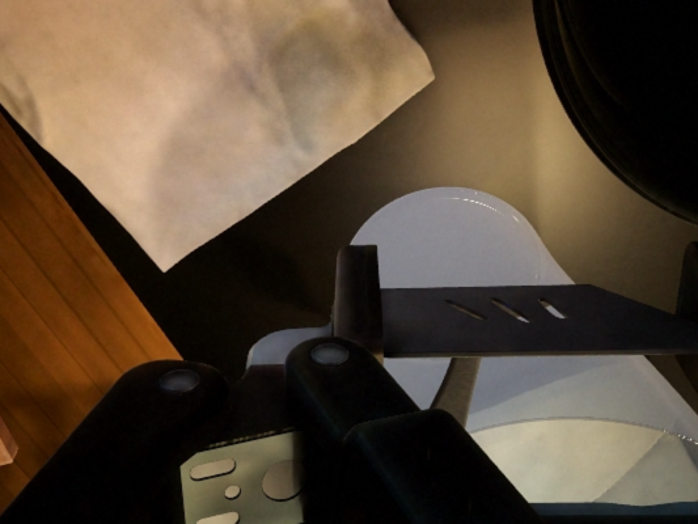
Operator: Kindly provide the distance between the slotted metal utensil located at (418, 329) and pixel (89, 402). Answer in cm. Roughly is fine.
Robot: 167 centimetres
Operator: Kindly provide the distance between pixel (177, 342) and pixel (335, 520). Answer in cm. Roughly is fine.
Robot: 68 centimetres
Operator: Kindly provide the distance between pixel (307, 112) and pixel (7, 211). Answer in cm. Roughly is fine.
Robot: 103 centimetres
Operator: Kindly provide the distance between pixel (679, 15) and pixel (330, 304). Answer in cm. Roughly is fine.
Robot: 33 centimetres
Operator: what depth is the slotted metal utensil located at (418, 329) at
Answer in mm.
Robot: 160 millimetres
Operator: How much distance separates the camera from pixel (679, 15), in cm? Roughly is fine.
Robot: 62 centimetres
